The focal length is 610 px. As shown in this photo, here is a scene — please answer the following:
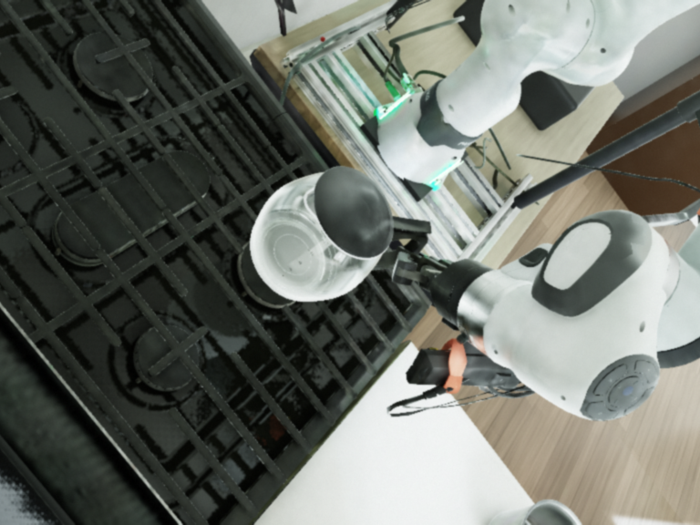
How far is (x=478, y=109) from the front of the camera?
3.140ft

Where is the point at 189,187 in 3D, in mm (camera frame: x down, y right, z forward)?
(-96, -206, 767)

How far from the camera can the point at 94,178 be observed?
0.694 metres

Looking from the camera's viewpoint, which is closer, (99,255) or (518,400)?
(99,255)

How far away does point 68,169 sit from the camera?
74.4 cm

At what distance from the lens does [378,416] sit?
0.856m

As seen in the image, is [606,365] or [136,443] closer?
[606,365]

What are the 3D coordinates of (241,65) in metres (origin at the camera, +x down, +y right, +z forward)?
(-0.294, -0.161, 0.897)

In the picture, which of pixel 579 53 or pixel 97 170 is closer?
pixel 97 170

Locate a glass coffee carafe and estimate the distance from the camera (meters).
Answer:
(312, 269), 0.679 meters

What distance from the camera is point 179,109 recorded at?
80.1cm

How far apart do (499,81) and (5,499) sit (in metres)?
0.796

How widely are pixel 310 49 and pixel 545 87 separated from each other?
2.082ft

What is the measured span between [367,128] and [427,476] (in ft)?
1.915

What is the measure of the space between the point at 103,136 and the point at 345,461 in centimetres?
51.4

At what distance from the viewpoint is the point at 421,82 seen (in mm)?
1314

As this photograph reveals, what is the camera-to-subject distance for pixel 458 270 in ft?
2.206

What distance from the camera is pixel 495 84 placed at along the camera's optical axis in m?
0.909

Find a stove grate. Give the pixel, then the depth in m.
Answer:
(406, 324), 0.904 m
